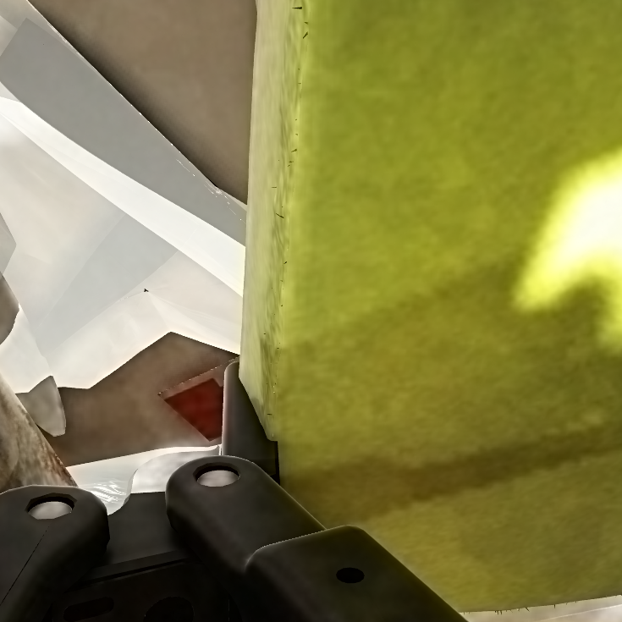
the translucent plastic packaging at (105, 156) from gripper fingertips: 12 cm
